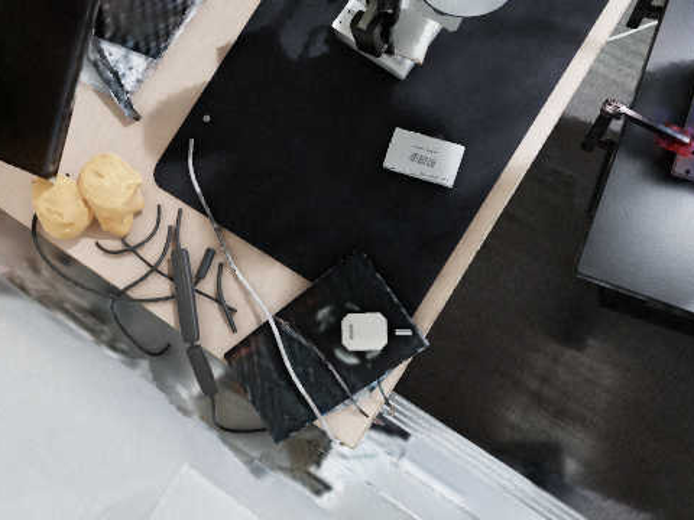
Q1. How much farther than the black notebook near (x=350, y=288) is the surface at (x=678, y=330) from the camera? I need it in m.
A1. ~0.550m

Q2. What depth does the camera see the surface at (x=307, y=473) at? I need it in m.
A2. ~0.919m

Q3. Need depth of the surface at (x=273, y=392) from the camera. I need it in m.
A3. ~0.775m

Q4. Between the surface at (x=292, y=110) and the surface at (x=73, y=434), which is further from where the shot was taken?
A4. The surface at (x=292, y=110)

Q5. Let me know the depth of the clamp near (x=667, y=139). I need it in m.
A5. ~0.763m

